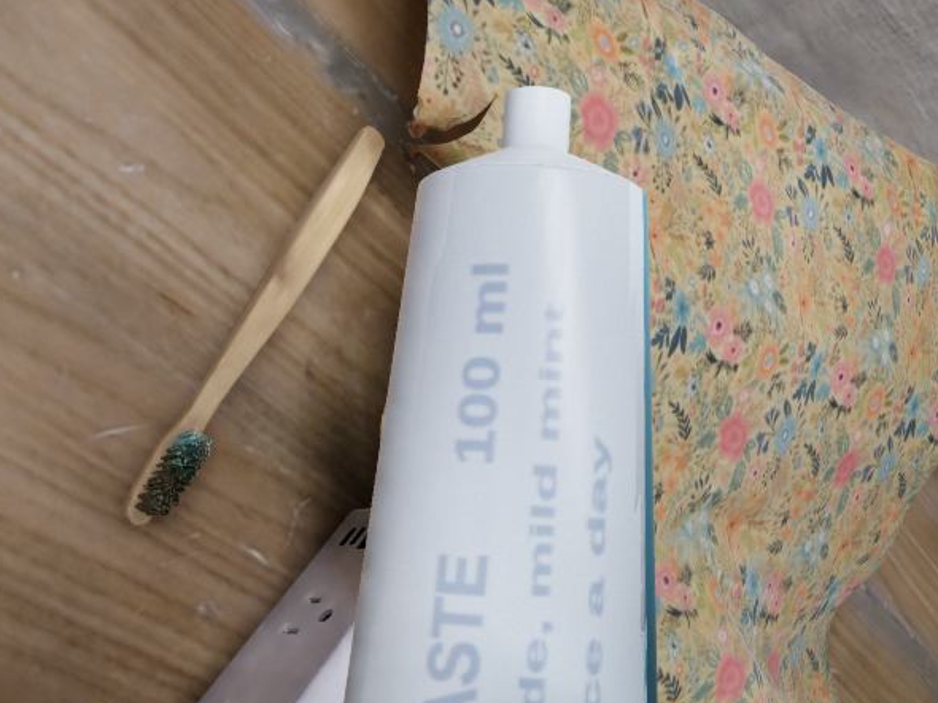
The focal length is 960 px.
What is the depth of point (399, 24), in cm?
43.4
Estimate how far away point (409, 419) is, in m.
0.142
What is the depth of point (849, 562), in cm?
56.9
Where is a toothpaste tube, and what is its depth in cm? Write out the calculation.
Pixel: (468, 584)
Edges: (356, 608), (656, 608)
Size in the image = 656 - 356 = 300 px
Actual size: about 4.6 cm
Depth = focal length * actual size / size in the image = 960 * 4.6 / 300 = 14.7 cm
